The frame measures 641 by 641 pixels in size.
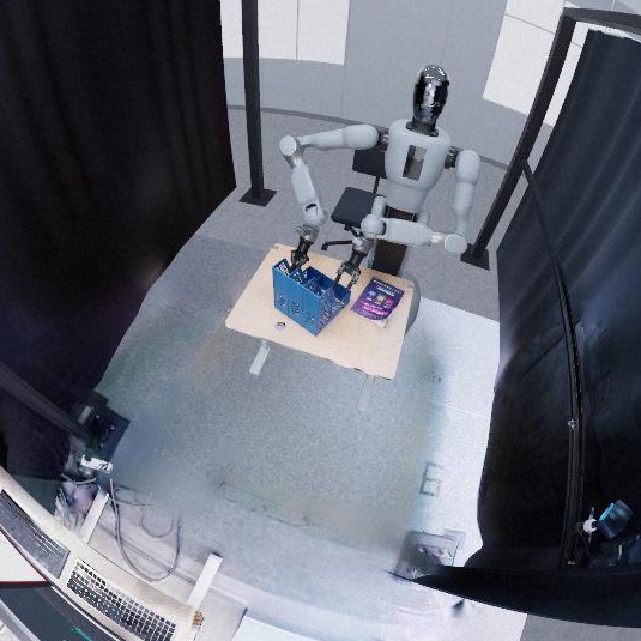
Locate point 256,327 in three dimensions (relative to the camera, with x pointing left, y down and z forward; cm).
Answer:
(28.7, 3.3, 152.6)

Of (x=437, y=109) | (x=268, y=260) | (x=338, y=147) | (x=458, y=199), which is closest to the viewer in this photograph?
(x=437, y=109)

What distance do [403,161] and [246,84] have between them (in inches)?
67.92

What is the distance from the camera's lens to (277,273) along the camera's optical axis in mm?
1382

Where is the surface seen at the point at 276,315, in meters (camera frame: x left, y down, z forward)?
(0.205, -0.022, 1.571)

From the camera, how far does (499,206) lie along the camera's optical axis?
7.563ft

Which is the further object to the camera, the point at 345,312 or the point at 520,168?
the point at 520,168

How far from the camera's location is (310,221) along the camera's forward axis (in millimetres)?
1404

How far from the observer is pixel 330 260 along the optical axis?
180.3cm

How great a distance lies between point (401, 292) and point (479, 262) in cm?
147.7

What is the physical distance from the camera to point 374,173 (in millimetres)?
2360

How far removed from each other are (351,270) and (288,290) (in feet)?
0.91

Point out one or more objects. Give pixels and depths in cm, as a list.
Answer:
- purple magazine [372, 304]: 163.2 cm

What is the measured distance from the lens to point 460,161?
3.891 feet

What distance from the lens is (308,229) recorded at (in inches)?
55.52

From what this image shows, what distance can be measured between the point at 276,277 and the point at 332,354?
1.335 ft

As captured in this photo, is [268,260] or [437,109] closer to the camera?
[437,109]

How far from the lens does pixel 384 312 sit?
1.60m
